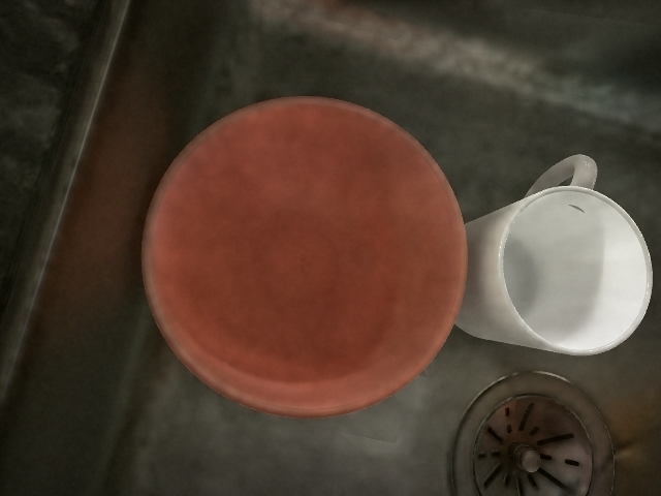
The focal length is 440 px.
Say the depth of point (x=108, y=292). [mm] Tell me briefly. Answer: Around 178 millimetres.
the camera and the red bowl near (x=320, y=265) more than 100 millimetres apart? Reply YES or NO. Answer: YES
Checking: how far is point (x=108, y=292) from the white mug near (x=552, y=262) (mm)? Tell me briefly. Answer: Approximately 243 millimetres.
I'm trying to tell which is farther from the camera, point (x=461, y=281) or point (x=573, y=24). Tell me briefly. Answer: Point (x=573, y=24) is farther.
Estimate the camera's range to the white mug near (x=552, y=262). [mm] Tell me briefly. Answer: Close to 269 millimetres.
